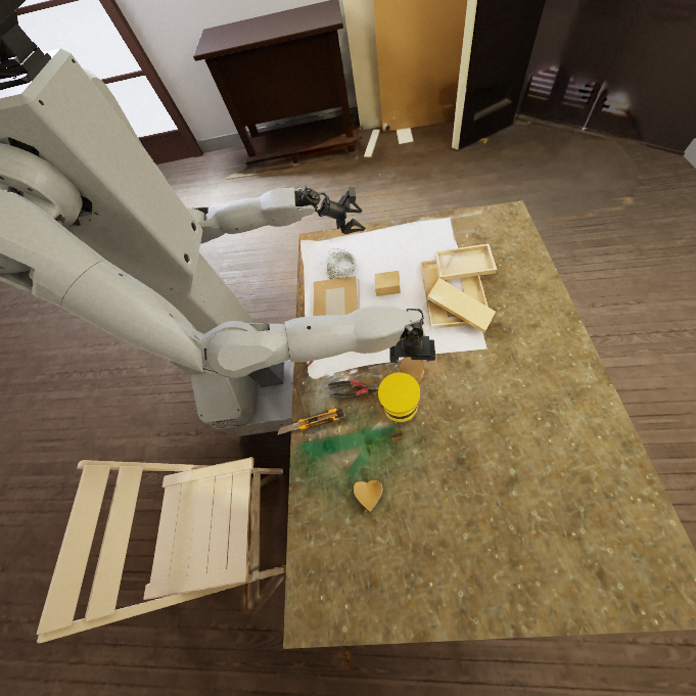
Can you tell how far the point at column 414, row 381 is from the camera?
87.0cm
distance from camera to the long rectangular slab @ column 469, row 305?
104.6cm
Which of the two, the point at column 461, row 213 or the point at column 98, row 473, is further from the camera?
the point at column 461, row 213
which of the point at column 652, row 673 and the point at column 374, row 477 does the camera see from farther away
the point at column 652, row 673
